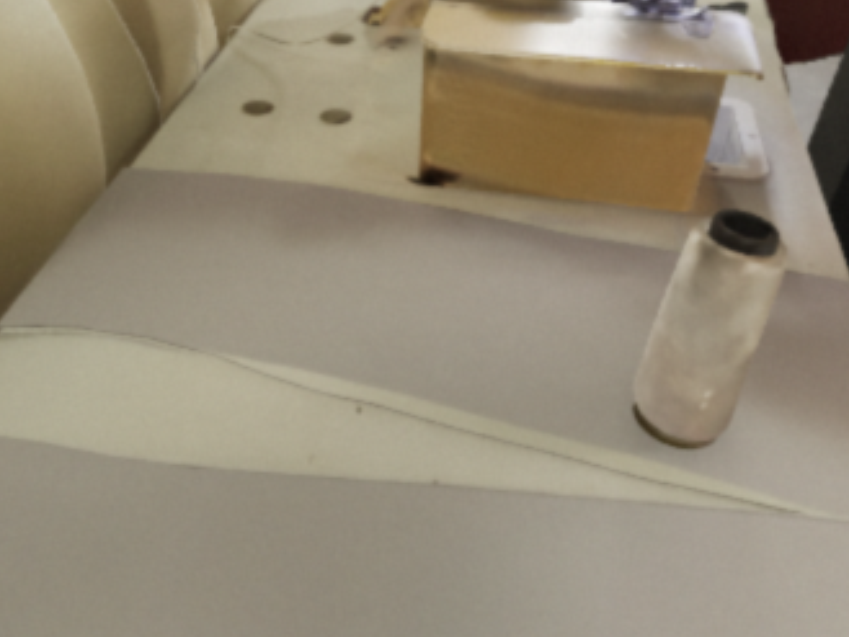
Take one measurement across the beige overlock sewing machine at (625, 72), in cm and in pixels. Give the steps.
Real span ≈ 21.2 cm
Edge pixels: (423, 72), (763, 72)
Span in pixels = 763 - 423 = 340 px
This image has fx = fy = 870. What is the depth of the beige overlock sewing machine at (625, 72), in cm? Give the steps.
Depth = focal length · real span / span in pixels = 870 · 21.2 / 340 = 54.2 cm
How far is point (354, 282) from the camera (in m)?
0.542
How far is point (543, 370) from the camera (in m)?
0.487
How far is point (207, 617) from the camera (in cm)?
36.5
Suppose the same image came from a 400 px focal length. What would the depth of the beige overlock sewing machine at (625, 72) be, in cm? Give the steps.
Depth = focal length · real span / span in pixels = 400 · 21.2 / 340 = 24.9 cm
